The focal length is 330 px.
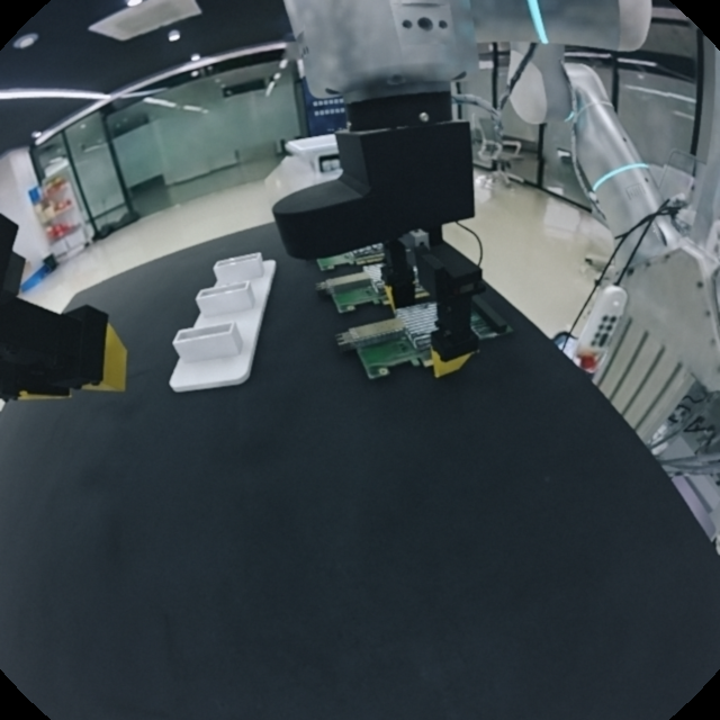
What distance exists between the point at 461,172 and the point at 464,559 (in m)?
0.214

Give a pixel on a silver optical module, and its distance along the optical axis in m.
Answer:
(347, 339), 0.271 m

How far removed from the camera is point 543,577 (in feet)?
0.429

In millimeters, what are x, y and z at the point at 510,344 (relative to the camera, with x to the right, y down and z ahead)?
(133, -13, 268)

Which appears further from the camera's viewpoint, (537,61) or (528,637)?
(537,61)

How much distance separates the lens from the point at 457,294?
0.173 meters

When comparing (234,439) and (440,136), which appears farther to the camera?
(234,439)

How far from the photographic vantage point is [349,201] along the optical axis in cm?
15.4

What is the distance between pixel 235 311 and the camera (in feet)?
1.100

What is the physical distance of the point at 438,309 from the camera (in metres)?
0.203

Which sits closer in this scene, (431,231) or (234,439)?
(431,231)

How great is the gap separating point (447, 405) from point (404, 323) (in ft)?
0.282

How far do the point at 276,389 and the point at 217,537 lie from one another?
0.124m

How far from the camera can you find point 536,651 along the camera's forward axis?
10.1 centimetres

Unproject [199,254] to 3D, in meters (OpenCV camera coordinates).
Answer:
(-0.285, -0.187, 0.512)

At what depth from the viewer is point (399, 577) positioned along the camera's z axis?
14.6 centimetres

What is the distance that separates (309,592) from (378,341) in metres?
0.199

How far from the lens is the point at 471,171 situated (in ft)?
0.520

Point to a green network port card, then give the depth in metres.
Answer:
(376,354), 0.268 metres
